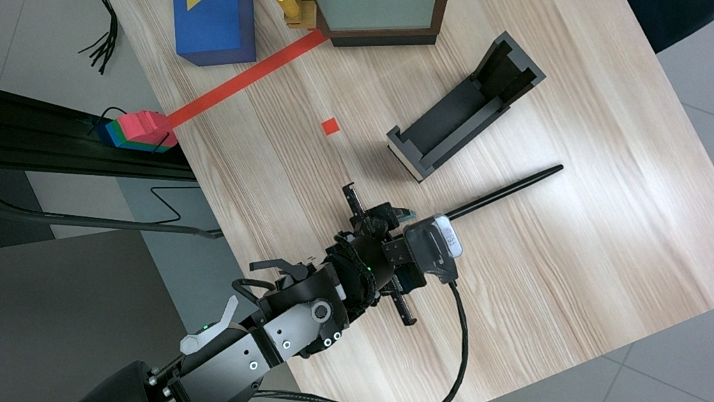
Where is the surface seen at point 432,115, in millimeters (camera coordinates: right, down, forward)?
(98, -111, 472)

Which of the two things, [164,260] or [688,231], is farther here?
[164,260]

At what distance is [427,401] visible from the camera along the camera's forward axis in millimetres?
494

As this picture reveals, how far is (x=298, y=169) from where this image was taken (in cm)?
50.2

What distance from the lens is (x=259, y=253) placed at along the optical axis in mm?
514

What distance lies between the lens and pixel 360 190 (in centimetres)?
49.3

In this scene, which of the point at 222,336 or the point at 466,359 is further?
the point at 466,359

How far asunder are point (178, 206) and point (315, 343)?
928 mm

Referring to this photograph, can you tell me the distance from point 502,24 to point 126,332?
115.5 centimetres

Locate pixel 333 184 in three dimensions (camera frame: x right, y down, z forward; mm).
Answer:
(-32, -22, 497)

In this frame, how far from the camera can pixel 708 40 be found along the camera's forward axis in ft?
3.508

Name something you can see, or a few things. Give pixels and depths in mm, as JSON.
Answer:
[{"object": "rack", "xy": [480, 93], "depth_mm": 463}, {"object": "black rod", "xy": [510, 191], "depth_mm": 454}]

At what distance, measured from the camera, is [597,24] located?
448mm

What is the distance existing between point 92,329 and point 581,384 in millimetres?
1433

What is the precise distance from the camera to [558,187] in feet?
1.515

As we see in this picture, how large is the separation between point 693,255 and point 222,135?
629mm

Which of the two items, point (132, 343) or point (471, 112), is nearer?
point (471, 112)

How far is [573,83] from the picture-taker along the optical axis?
454 mm
